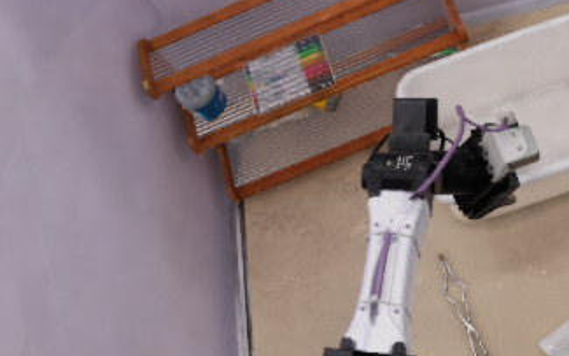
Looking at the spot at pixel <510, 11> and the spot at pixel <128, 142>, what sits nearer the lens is the spot at pixel <128, 142>.
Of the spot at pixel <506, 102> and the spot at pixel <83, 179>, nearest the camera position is the spot at pixel <83, 179>.
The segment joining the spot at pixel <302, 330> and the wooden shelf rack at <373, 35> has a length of 19.5 in.
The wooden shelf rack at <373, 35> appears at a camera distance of 47.5 in.
